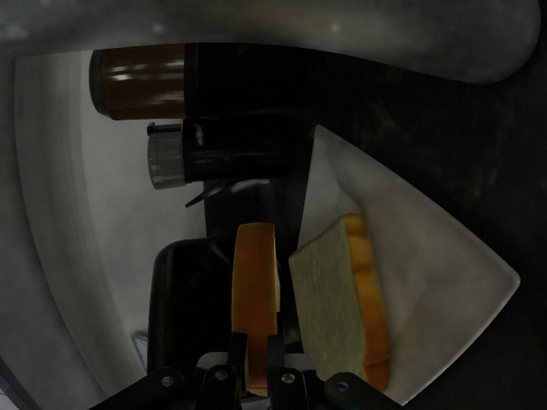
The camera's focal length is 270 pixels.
(1) The thin dark rod @ (202, 197) to the bread slice @ (253, 260), how far?
A: 24.4 centimeters
B: 5.8 centimeters
C: 11.9 centimeters
D: 2.8 centimeters
Solution: A
(2) Estimate the camera's range to the dark jar @ (249, 138).
A: 20.7 centimeters
B: 31.0 centimeters
C: 9.2 centimeters
D: 13.8 centimeters
Solution: B
(3) Looking at this photo, would you say the bread slice @ (253, 260) is nearer to the camera than the translucent grey cap @ (171, 145)?
A: No
B: Yes
Solution: B
(4) Who's farther from the camera here, the thin dark rod @ (202, 197) or the surface at (392, 298)?
A: the thin dark rod @ (202, 197)
B: the surface at (392, 298)
Solution: A
(5) Of the surface at (149, 227) and the surface at (308, 366), which lies nearer to the camera?
A: the surface at (308, 366)
B: the surface at (149, 227)
Solution: A
(6) Work out how far the white plate @ (451, 303) is from the camera's viewpoint.
A: 9.6 centimeters
B: 16.0 centimeters
Solution: A
(7) How far would I have to move to get from the white plate @ (451, 303) to the surface at (392, 298) in a straight line?
A: 5.0 centimeters
B: 3.0 centimeters
Solution: A
(8) how far away is the surface at (323, 281) from the camera in this shot
A: 33.6 centimeters
B: 102.0 centimeters
C: 19.2 centimeters
D: 58.5 centimeters
Solution: C
